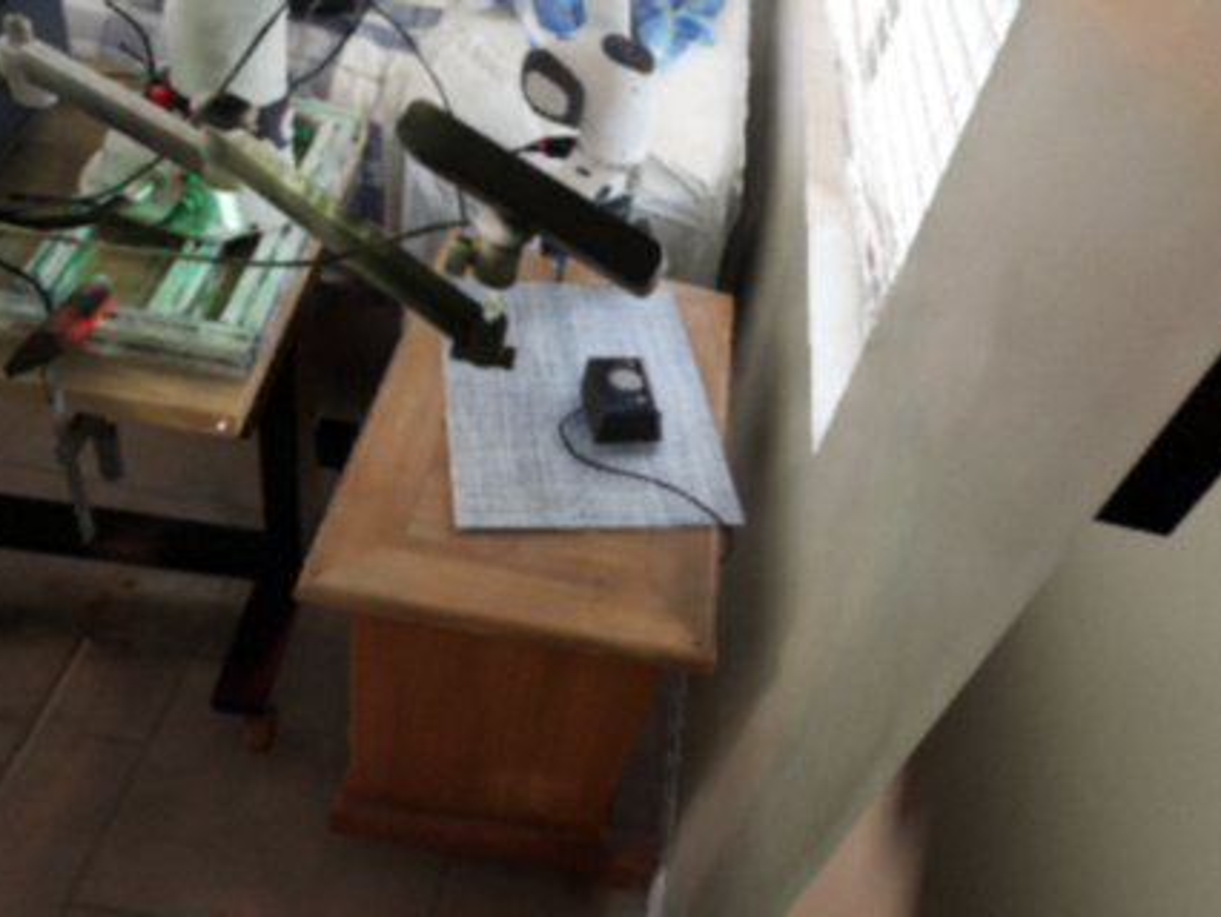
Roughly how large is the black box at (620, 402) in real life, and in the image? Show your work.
Physical span ≈ 10.6 cm
Edges: (620, 358), (620, 444)
Apparent span = 444 − 358 = 86 px
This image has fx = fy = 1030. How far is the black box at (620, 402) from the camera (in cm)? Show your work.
Depth = focal length × physical span ÷ apparent span = 1030 × 10.6 ÷ 86 = 127.0 cm
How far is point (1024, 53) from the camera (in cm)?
76.3
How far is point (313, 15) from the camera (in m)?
1.669
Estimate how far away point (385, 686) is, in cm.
120.2
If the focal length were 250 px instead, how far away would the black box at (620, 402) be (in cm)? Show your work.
Depth = focal length × physical span ÷ apparent span = 250 × 10.6 ÷ 86 = 30.8 cm
